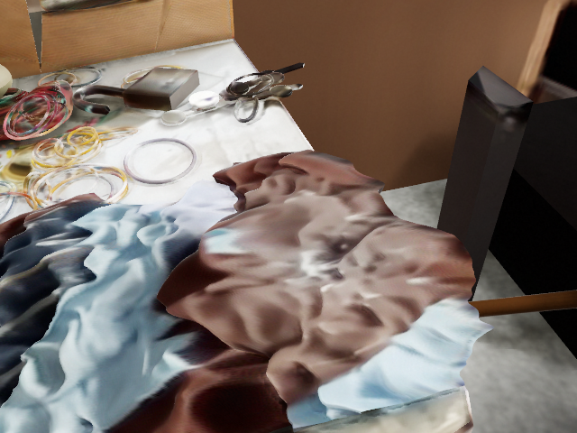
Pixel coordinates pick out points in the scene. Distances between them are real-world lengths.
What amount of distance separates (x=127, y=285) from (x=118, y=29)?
0.907 feet

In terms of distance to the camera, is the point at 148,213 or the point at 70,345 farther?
the point at 148,213

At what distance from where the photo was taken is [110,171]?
1.111ft

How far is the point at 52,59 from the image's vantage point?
443 mm

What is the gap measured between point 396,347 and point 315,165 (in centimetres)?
13.1

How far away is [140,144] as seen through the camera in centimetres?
36.1

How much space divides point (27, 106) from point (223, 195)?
17.6 centimetres

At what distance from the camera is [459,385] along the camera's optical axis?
0.22 meters

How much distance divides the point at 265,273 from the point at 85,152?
17.5cm

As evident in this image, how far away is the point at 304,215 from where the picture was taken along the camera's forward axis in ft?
0.95

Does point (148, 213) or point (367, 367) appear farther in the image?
point (148, 213)

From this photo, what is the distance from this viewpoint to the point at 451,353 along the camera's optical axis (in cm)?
23.3

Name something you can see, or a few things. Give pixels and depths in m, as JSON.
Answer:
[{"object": "brown rag", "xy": [261, 279], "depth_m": 0.244}, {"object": "thin rubber bands", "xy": [31, 198], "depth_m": 0.319}, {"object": "yellow rubber bands", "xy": [36, 151], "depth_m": 0.358}, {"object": "thin purple-grey ring", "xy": [141, 179], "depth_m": 0.332}, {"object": "keys", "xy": [264, 78], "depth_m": 0.415}, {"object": "gray padlock", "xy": [181, 84], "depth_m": 0.402}]

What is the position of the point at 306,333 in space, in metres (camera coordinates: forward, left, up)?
(0.230, -0.008, -0.049)

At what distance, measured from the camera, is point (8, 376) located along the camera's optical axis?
0.730 feet

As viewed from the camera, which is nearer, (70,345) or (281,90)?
(70,345)

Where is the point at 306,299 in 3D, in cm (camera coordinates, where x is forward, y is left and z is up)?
(24.0, -0.8, -3.7)

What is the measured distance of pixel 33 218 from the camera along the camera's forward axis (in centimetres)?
29.0
